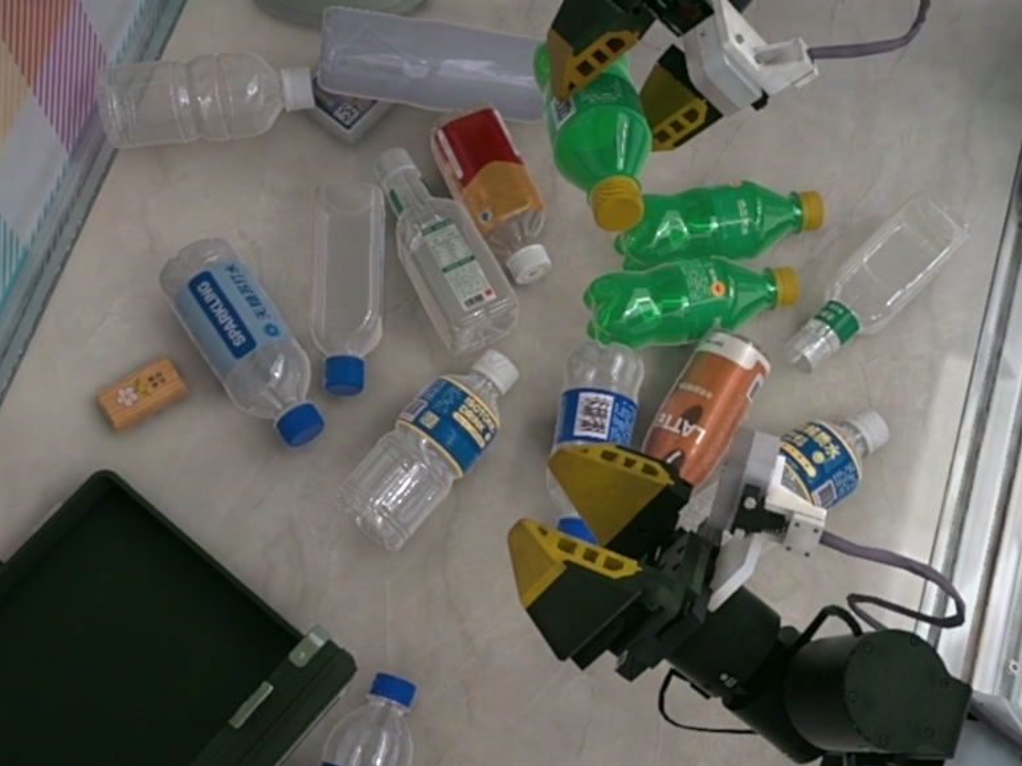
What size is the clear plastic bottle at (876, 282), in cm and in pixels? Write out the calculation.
Physical span ≈ 14.6 cm
Opposite edges: (819, 339), (950, 209)
Span in pixels = sqrt((950 - 819)^2 + (339 - 209)^2) = 185 px
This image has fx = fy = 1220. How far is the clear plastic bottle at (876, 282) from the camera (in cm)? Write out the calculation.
Depth = focal length * physical span / span in pixels = 1220 * 14.6 / 185 = 96.3 cm
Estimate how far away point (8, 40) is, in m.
0.854
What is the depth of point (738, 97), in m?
0.694
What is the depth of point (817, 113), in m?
1.018
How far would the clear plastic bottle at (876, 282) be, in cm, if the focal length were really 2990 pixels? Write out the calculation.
Depth = focal length * physical span / span in pixels = 2990 * 14.6 / 185 = 236.0 cm
